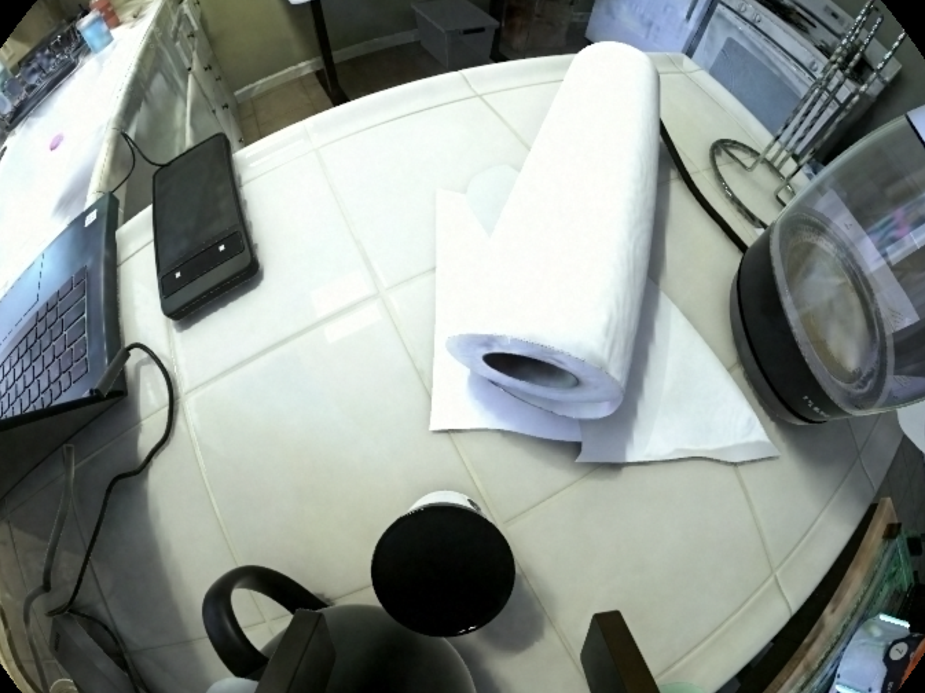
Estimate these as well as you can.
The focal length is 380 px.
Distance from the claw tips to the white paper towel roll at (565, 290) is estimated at 12 cm.
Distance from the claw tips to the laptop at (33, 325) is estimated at 42 cm.
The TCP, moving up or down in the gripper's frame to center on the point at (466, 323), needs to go 8 cm up.
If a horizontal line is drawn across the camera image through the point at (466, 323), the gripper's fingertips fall below it.
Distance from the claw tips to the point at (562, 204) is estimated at 17 cm.
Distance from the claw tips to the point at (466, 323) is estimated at 11 cm.
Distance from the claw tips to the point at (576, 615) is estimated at 13 cm.
